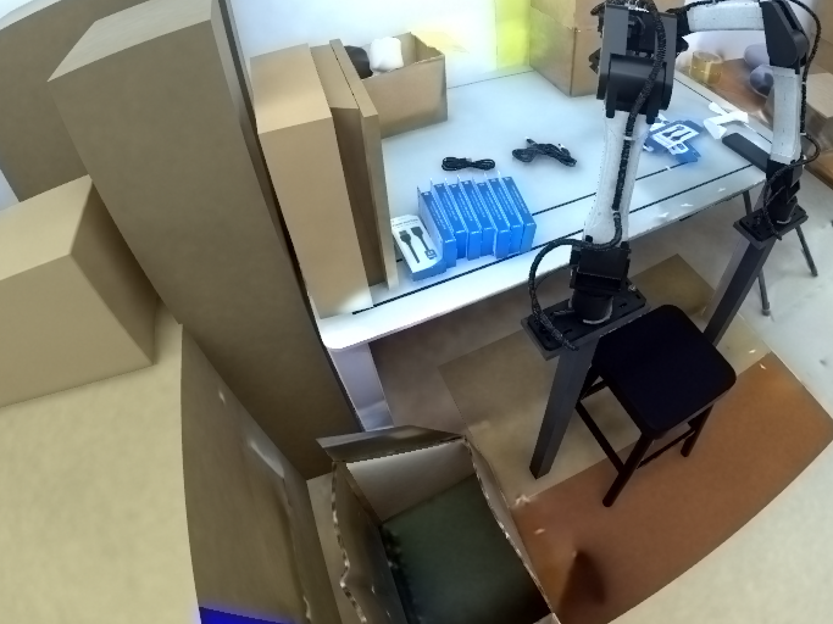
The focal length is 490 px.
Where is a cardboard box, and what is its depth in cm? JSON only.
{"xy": [329, 243], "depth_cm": 69.2}
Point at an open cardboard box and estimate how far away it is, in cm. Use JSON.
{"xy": [406, 483], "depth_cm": 107.5}
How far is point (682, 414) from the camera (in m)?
0.939
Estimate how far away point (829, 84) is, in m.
1.183
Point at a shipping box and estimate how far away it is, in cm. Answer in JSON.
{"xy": [59, 305], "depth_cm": 53.2}
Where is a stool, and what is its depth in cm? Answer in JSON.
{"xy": [692, 375], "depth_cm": 100.7}
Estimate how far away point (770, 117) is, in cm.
126.6
